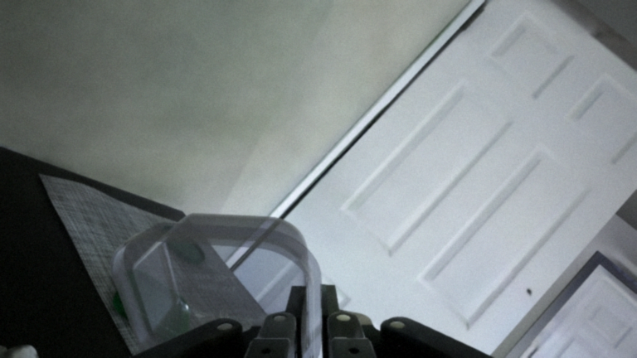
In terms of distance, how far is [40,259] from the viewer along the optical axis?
319 mm

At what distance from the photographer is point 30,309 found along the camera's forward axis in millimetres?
269

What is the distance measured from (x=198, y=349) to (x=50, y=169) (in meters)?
0.49

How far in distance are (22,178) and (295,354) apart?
43.5cm

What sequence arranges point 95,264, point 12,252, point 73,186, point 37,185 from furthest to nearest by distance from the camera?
point 73,186
point 37,185
point 95,264
point 12,252

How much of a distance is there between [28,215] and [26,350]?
267 millimetres

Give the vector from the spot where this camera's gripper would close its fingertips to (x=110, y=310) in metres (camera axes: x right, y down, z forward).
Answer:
(-0.197, 0.064, 0.162)

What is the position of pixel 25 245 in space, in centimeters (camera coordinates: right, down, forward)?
(-26.9, 6.1, 31.9)

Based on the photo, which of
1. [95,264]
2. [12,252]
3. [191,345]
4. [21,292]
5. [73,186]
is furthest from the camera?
[73,186]

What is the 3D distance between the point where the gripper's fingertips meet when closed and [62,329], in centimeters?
23.4

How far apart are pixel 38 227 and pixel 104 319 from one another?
12.4cm

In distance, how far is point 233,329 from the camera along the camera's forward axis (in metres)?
0.12

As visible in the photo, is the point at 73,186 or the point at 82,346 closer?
the point at 82,346

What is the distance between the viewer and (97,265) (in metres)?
0.37

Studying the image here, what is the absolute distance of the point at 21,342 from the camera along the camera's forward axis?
242mm

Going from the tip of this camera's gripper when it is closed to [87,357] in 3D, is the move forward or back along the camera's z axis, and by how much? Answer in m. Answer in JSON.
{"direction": "forward", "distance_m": 0.102}

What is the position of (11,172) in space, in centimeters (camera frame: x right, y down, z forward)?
(-34.8, -0.7, 39.4)

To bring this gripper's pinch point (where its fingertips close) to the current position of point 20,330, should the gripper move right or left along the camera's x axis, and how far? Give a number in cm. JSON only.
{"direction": "left", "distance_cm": 21.1}

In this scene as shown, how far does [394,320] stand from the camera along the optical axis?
12.4 centimetres

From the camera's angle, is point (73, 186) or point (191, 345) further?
point (73, 186)

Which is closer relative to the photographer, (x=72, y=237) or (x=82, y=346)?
(x=82, y=346)

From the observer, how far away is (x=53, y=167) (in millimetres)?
477

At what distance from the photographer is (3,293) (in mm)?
263

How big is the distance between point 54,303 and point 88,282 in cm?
5.3

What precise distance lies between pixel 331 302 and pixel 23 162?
0.47 meters

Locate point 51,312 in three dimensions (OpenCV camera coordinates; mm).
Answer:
(-216, 108, 281)

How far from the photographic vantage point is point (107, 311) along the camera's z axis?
1.086 ft
